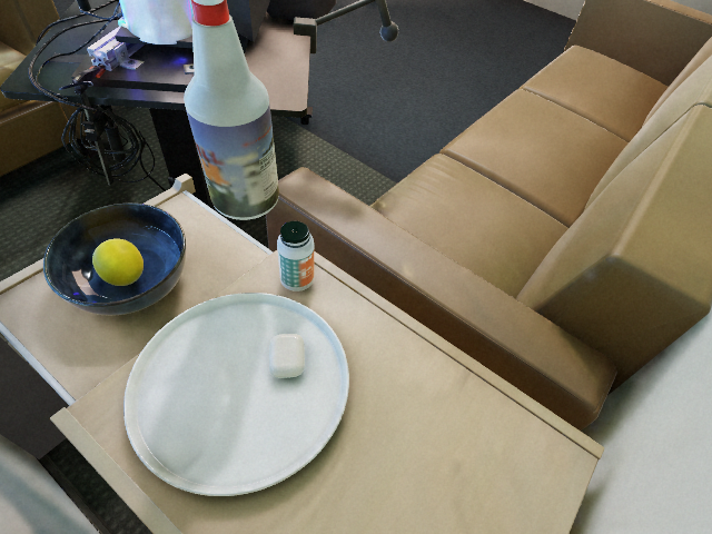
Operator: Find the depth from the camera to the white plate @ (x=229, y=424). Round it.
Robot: Approx. 21 inches
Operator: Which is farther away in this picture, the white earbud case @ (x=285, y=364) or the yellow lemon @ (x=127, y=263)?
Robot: The yellow lemon
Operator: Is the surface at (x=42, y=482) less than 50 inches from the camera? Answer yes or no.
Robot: Yes
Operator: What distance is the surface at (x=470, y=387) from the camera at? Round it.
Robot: Approx. 24 inches
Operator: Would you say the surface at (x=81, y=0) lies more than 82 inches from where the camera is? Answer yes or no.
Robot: No
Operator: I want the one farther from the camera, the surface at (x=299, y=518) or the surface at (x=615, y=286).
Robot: The surface at (x=615, y=286)
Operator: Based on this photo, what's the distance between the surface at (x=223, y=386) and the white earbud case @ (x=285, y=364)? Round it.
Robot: Approx. 3 inches
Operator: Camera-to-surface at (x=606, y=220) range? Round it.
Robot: Approx. 29 inches
